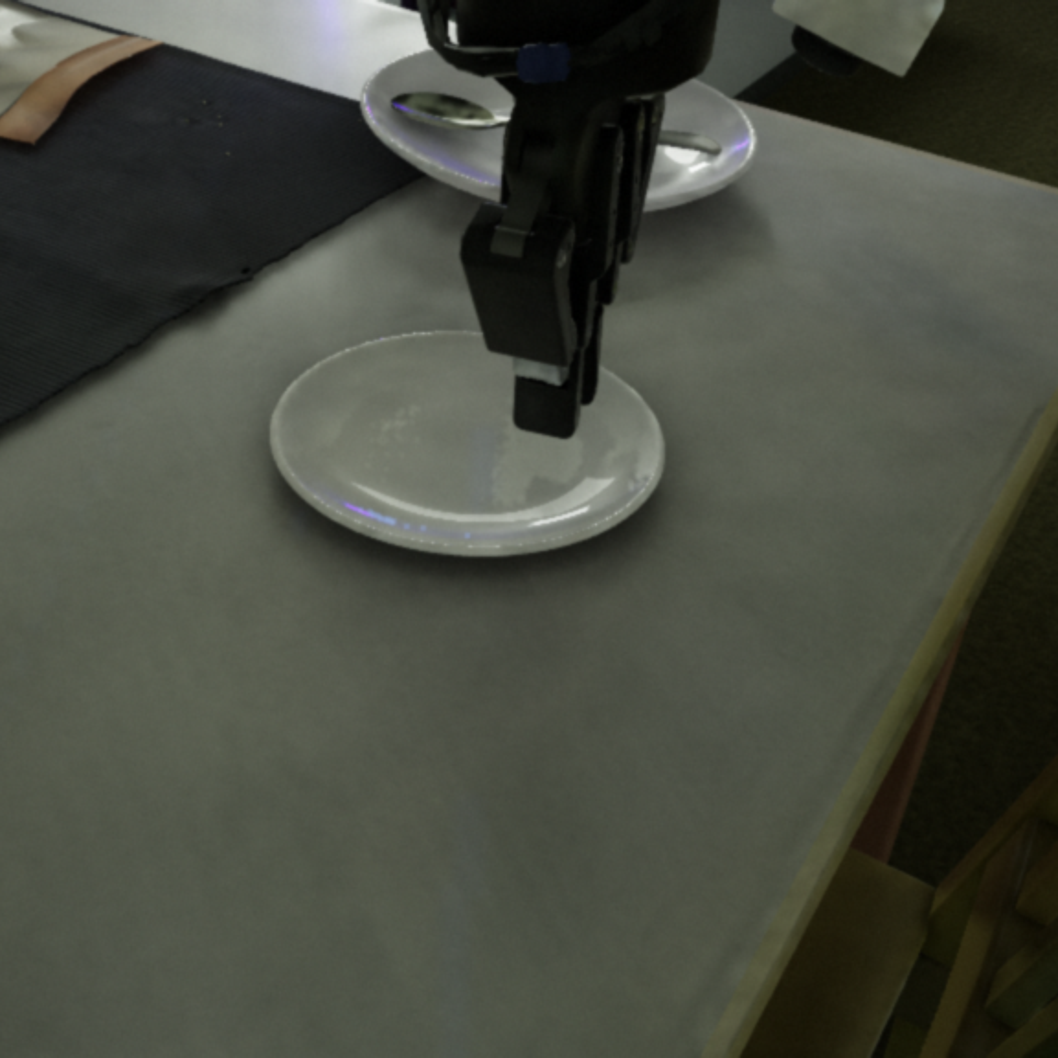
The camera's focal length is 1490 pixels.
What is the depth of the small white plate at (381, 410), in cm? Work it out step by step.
Real size: about 13.8 cm
Opposite edges: (270, 426), (664, 462)
Apparent size = sqrt((664 - 270)^2 + (462 - 426)^2) = 396 px
Distance = focal length * real size / apparent size = 1490 * 13.8 / 396 = 51.9 cm
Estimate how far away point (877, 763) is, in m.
0.43
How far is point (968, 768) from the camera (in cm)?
150.2
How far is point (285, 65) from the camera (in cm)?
82.3
